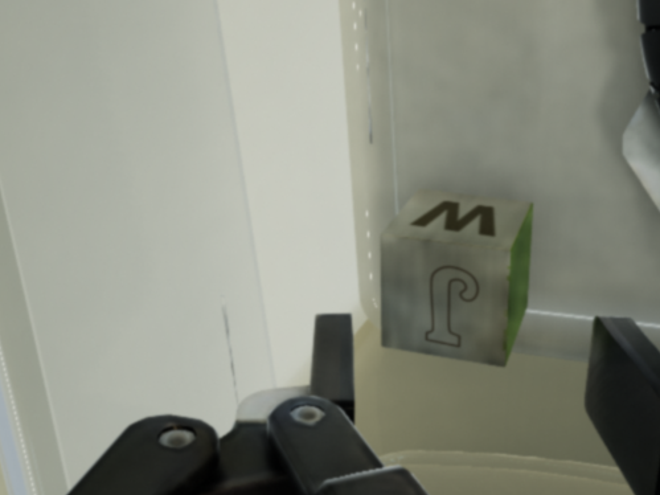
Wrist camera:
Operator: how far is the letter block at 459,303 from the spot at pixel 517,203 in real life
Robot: ~3.3 cm
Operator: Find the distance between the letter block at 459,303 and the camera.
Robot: ~18.3 cm
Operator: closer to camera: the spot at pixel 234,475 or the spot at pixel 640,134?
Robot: the spot at pixel 234,475
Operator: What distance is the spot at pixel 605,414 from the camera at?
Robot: ~15.6 cm
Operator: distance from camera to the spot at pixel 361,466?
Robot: ~10.8 cm
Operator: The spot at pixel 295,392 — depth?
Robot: ~13.9 cm
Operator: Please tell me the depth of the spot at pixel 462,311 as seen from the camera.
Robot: ~18.3 cm
